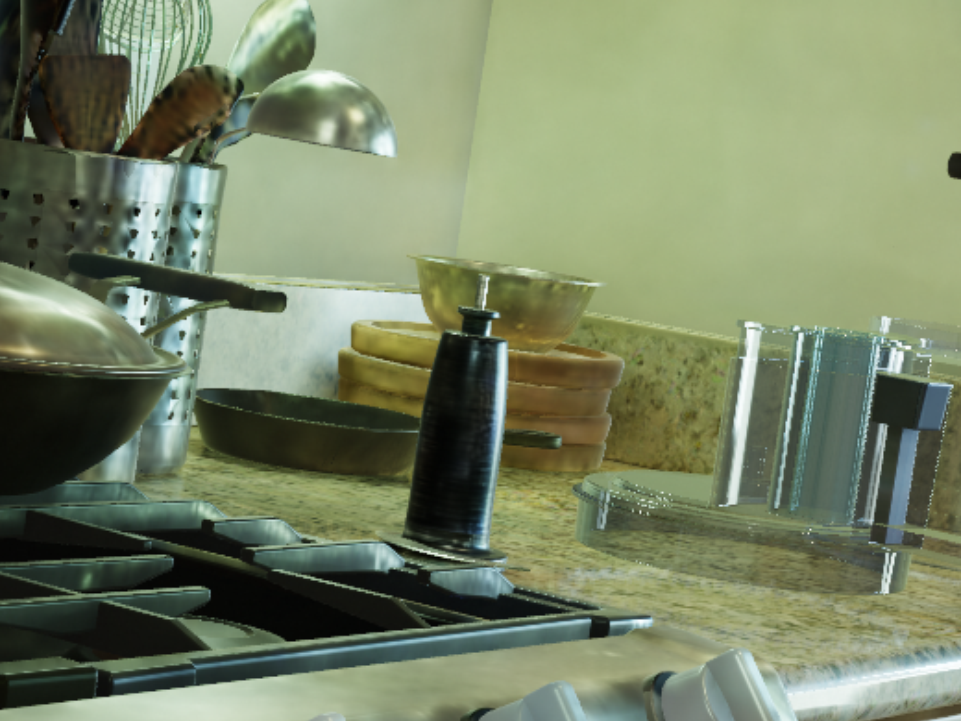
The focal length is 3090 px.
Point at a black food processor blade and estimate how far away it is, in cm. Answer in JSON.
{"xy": [470, 402], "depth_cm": 155.9}
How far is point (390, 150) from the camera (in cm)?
174.3
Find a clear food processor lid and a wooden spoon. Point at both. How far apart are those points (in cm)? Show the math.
Clear food processor lid: pixel (838, 464), depth ≈ 168.4 cm
Wooden spoon: pixel (176, 121), depth ≈ 170.4 cm
Offset across the image ≈ 40.9 cm
Depth offset = 170.4 − 168.4 = 2.0 cm
Total distance = √(offset across the image² + depth offset²) = √(40.9² + 2.0²) = 40.9 cm
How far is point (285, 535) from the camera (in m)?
1.423
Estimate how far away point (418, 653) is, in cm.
120.3
